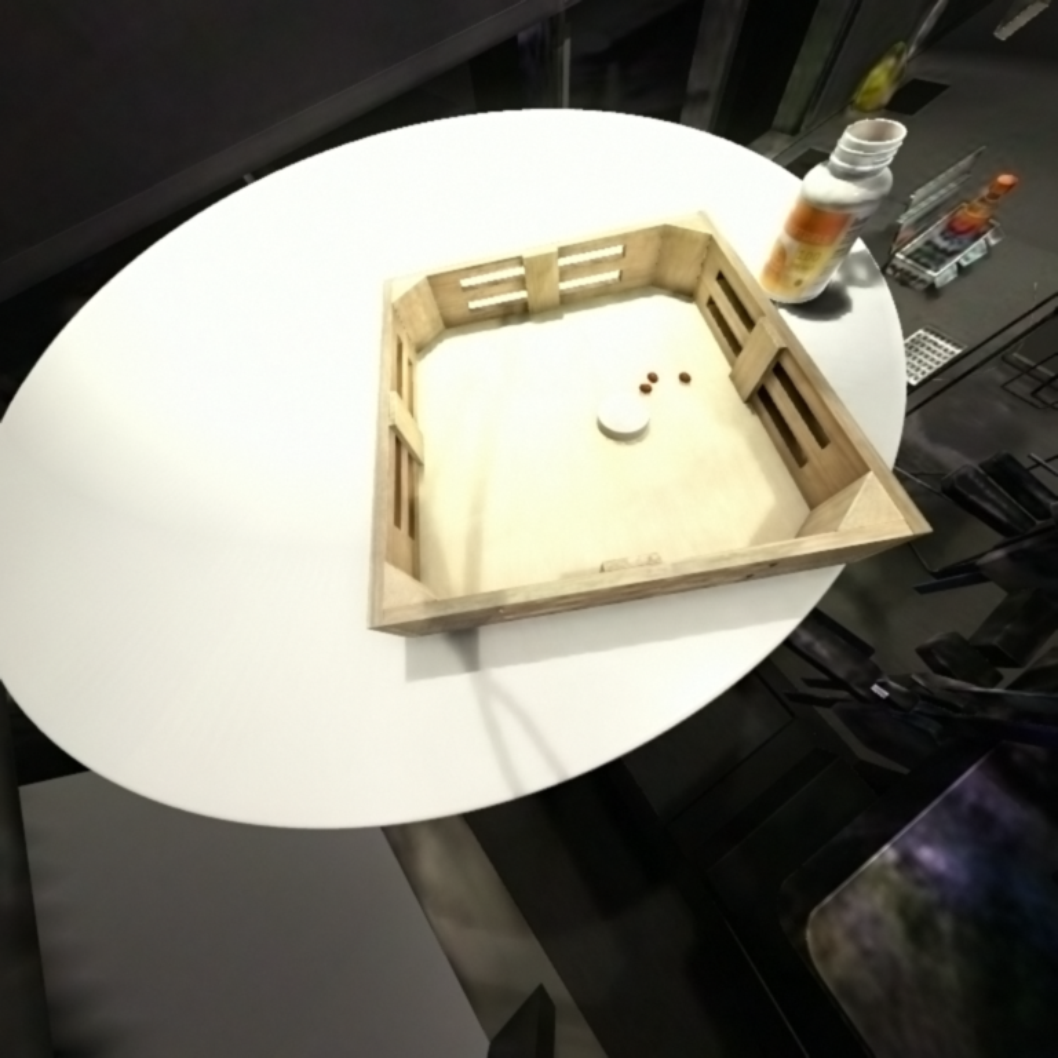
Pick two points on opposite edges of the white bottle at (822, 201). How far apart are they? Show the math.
Real span ≈ 5.6 cm
Edges: (800, 187), (863, 229)
Span in pixels = √((863 - 800)² + (229 - 187)²) = 76 px
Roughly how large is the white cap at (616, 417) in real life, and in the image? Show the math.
Real span ≈ 3.9 cm
Edges: (596, 417), (649, 417)
Span in pixels = 649 - 596 = 53 px
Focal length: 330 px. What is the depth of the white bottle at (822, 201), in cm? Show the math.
Distance = focal length · real span / span in pixels = 330 · 5.6 / 76 = 24.3 cm
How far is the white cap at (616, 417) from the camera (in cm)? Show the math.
Distance = focal length · real span / span in pixels = 330 · 3.9 / 53 = 24.3 cm
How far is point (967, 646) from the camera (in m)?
0.239
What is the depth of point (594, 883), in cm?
95.4
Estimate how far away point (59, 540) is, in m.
0.281
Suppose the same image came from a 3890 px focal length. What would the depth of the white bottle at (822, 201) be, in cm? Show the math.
Distance = focal length · real span / span in pixels = 3890 · 5.6 / 76 = 286.6 cm
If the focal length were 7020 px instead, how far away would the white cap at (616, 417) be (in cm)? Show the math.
Distance = focal length · real span / span in pixels = 7020 · 3.9 / 53 = 516.6 cm
